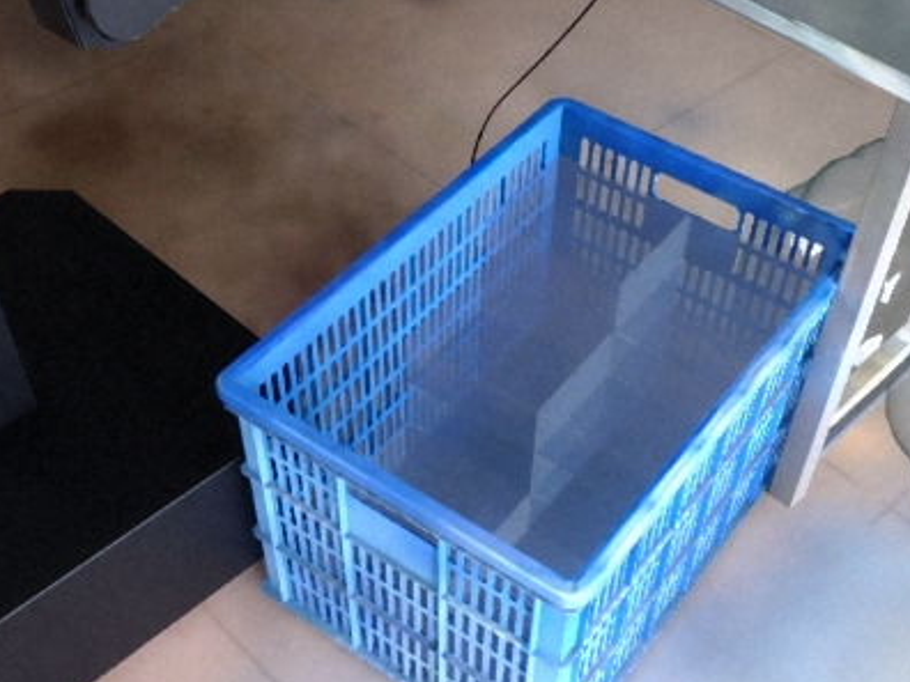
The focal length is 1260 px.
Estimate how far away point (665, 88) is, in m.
2.379
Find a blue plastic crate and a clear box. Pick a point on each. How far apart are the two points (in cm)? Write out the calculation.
Blue plastic crate: at (368, 602), depth ≈ 148.6 cm
Clear box: at (518, 460), depth ≈ 161.6 cm
Offset across the image ≈ 24.6 cm
Depth offset = 161.6 - 148.6 = 13.0 cm
Total distance = sqrt(offset across the image^2 + depth offset^2) = sqrt(24.6^2 + 13.0^2) = 27.8 cm
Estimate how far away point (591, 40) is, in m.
2.472
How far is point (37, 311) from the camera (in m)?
1.609
